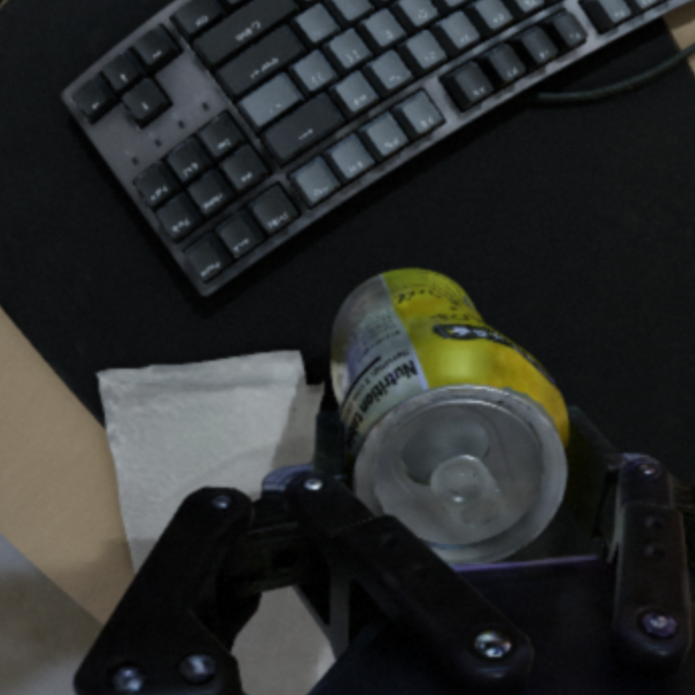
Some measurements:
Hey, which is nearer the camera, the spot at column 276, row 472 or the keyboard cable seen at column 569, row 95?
spot at column 276, row 472
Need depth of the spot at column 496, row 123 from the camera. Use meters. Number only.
0.293
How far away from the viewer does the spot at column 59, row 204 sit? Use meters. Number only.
0.297
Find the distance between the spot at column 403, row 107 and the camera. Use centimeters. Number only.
25.6
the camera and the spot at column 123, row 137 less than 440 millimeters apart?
yes
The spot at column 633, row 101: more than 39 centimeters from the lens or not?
no
